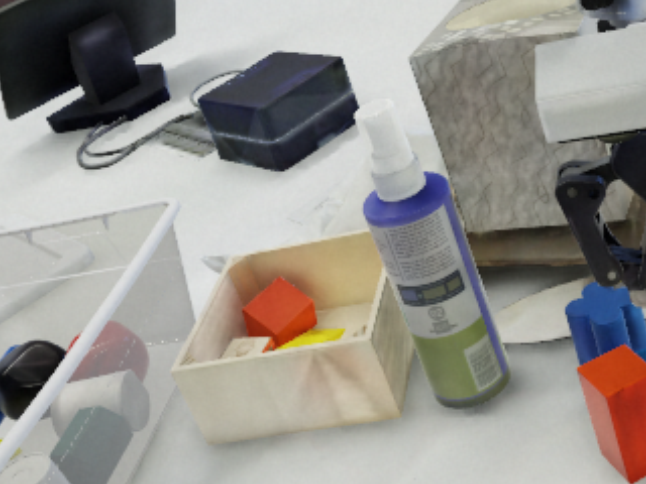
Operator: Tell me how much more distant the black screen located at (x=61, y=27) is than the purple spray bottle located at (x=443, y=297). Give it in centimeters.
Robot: around 69.1 centimetres
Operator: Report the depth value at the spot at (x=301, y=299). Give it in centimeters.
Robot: around 72.1 centimetres
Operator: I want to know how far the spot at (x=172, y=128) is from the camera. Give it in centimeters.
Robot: around 119.7 centimetres
